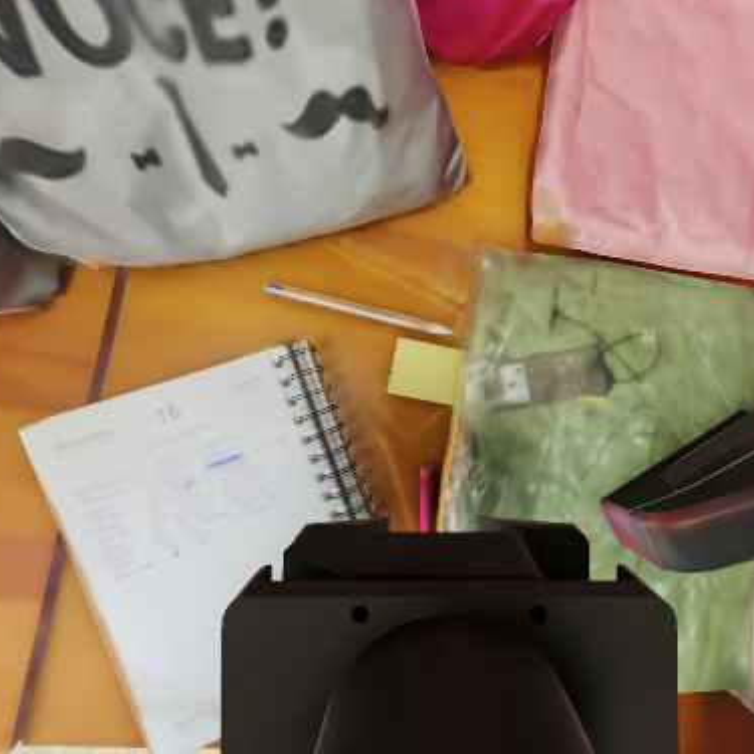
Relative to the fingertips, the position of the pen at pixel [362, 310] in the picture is higher.
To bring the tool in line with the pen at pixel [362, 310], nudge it left.
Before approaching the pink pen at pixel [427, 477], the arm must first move 0.2 cm to the left and 1.4 cm up.
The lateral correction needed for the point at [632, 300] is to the right.
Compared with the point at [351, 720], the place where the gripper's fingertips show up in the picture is higher.
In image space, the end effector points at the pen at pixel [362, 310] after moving up.
